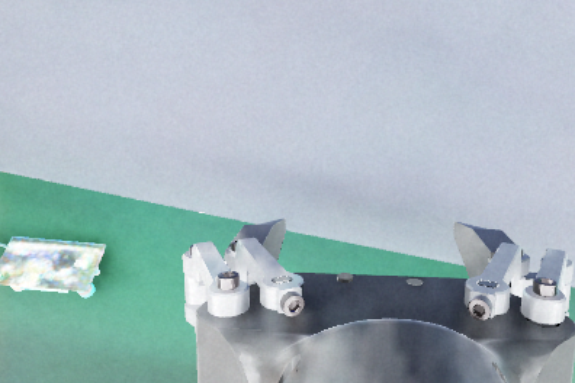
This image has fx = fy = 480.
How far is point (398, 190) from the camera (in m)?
0.291
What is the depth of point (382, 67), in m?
0.269
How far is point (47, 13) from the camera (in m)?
0.257
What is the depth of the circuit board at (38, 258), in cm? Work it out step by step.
Physical size ~ 3.5 cm
Opposite edges: (36, 290), (40, 239)
Size in pixels = sqrt((40 - 36)**2 + (290 - 239)**2) = 51 px
Distance from the camera = focal length * physical size / size in pixels = 480 * 3.5 / 51 = 32.9 cm
